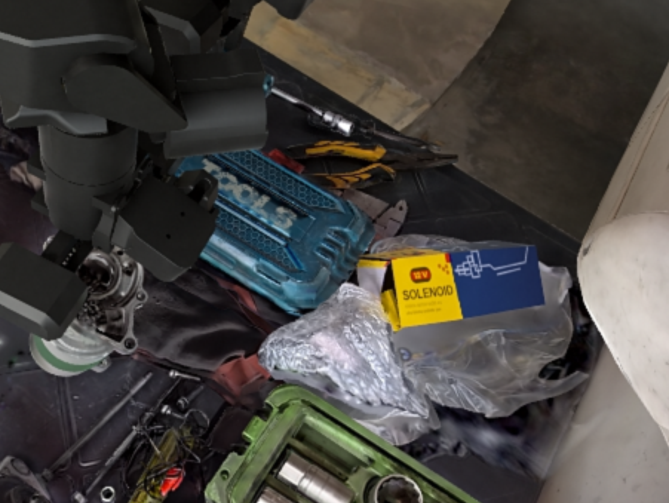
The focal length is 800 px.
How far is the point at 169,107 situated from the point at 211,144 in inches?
2.33

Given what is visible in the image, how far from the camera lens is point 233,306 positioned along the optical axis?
753mm

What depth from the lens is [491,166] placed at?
5.991 feet

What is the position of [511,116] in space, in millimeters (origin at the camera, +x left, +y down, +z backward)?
(-414, -315, -1919)

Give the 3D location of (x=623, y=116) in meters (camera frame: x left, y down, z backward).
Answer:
(-0.703, -0.326, -1.990)

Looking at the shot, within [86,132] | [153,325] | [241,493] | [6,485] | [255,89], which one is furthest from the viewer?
[153,325]

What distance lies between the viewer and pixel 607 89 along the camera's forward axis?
202.7cm

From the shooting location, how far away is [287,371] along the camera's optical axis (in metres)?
0.692

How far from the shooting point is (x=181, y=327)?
2.389 ft

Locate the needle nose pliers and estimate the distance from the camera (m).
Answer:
[380, 175], 0.877 m

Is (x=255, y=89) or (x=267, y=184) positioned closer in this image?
(x=255, y=89)

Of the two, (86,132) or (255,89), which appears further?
(255,89)

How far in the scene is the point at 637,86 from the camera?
205.1 centimetres

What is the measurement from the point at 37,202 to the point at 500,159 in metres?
1.444

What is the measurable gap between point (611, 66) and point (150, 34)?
6.020 ft

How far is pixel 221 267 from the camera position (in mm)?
749

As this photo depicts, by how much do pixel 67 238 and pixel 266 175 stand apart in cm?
28.2

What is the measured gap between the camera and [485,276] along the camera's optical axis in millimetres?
762
